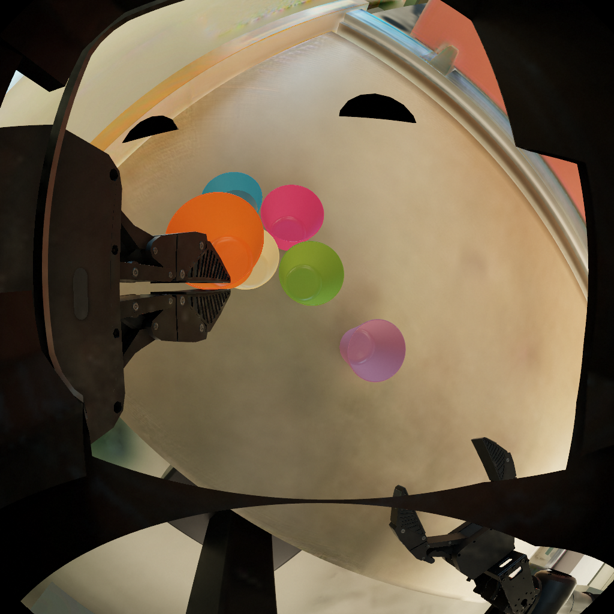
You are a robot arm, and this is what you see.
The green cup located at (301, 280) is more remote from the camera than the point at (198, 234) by twenty-six centimetres.
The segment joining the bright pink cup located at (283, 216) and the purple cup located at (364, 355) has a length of twenty-four centimetres.
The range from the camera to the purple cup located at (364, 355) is forty-two centimetres.
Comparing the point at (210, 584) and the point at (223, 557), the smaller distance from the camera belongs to the point at (210, 584).
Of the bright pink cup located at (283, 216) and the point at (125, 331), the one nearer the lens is the point at (125, 331).
